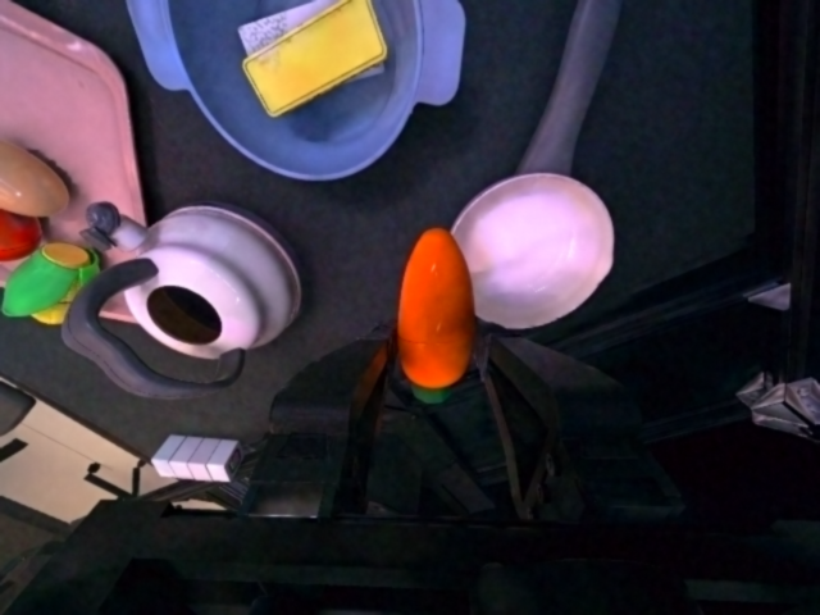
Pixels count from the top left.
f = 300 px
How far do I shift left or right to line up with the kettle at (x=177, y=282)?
left: 6.5 inches

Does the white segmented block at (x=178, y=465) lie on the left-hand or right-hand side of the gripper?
left

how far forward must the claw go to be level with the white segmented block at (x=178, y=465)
3.1 inches

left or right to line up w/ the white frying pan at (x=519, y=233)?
right

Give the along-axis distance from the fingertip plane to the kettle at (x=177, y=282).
2.0 inches

